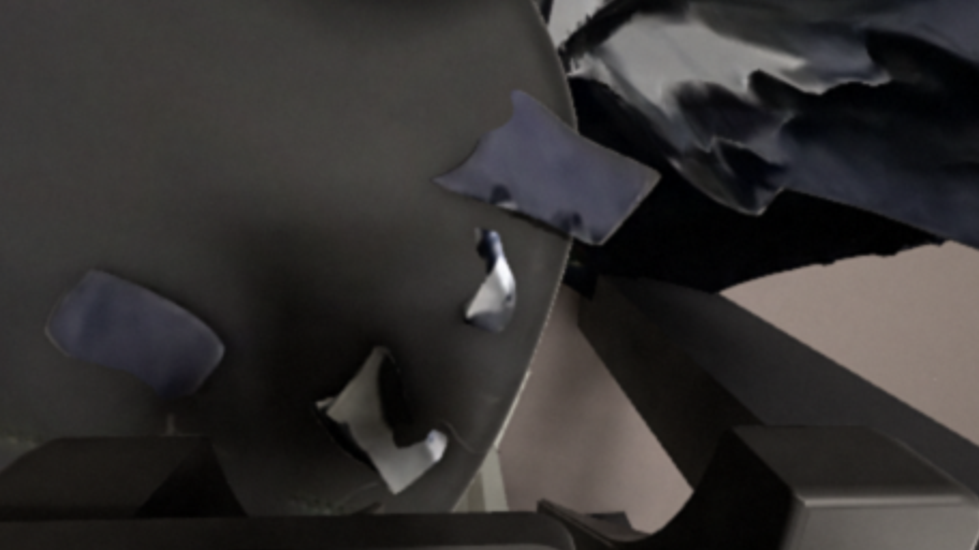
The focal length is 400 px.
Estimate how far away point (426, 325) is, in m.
0.213
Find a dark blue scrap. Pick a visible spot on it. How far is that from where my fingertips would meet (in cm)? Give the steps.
Where the fingertips would meet: pixel (461, 511), depth ≈ 13.8 cm
Dark blue scrap: pixel (548, 170), depth ≈ 18.5 cm
Ahead = object depth - fingertip depth = 18.5 - 13.8 = 4.7 cm
Right of the fingertips ≈ 4.0 cm
Down from the fingertips ≈ -12.7 cm
Total distance = √(ahead² + right² + down²) = √(4.7² + 4.0² + (-12.7)²) = 14.1 cm
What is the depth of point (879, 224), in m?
0.322
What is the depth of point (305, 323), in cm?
21.3
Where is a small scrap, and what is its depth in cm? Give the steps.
Pixel: (492, 314)
Edge pixels: (486, 330), (499, 236)
Size in the image = √((499 - 486)² + (330 - 236)²) = 95 px
Actual size ≈ 4.9 cm
Distance = focal length × actual size / size in the image = 400 × 4.9 / 95 = 20.6 cm
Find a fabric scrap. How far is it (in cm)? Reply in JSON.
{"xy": [355, 430], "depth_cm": 21.2}
